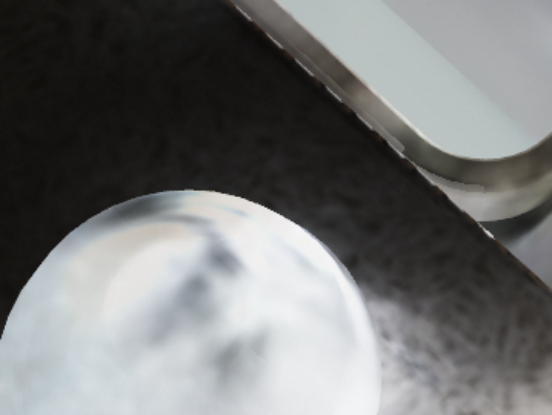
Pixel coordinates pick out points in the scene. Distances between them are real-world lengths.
the spot at pixel [497, 215] / the spot at pixel [200, 28] distance: 30 centimeters
the spot at pixel [535, 318] depth: 133 centimeters
the spot at pixel [322, 408] vs the spot at pixel [497, 215] farther: the spot at pixel [497, 215]
the spot at pixel [151, 257] distance from lens: 118 centimeters
